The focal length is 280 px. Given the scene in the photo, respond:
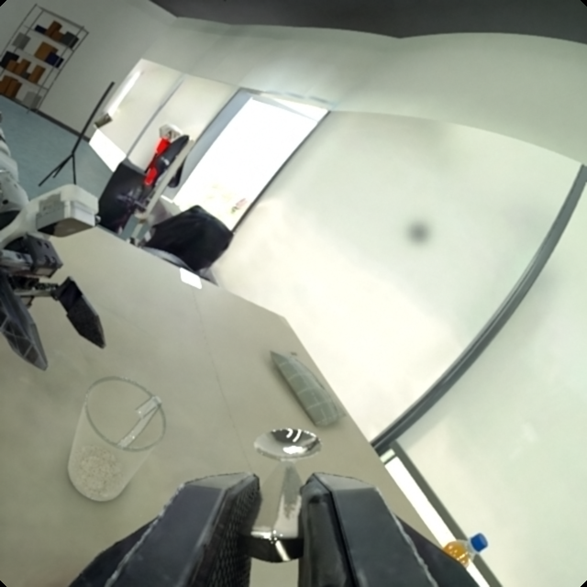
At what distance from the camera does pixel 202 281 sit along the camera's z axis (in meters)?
0.782

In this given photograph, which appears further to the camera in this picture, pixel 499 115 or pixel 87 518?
pixel 499 115

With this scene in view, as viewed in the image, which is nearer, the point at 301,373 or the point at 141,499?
the point at 141,499

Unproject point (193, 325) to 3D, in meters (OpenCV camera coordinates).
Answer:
(-0.209, 0.066, 0.567)

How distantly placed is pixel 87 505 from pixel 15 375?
0.162 m

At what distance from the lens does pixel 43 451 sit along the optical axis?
165 millimetres

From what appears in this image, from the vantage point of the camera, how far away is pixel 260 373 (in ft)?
1.926

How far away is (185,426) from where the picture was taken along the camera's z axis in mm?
337

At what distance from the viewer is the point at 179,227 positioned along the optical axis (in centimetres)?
154.7

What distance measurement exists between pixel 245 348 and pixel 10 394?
496 mm

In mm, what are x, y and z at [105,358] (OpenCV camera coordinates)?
(-262, 90, 327)

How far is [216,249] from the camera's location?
1.737 m

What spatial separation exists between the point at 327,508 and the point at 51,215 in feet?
0.771

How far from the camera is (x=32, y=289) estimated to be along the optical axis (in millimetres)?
170

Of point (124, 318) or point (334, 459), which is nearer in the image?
point (124, 318)

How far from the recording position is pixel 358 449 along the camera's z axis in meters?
0.564

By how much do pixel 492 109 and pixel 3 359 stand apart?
68.95 inches
